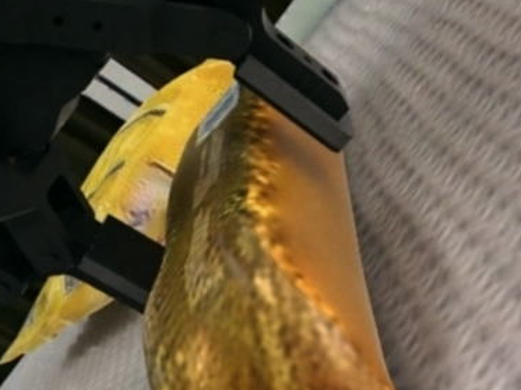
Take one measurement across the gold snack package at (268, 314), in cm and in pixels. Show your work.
Actual size ~ 5.6 cm
Opposite edges: (142, 344), (367, 292)
Size in pixels = sqrt((367 - 142)**2 + (344 - 292)**2) = 231 px
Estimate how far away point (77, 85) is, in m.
0.16
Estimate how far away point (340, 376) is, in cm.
12.0
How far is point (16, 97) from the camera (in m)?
0.16
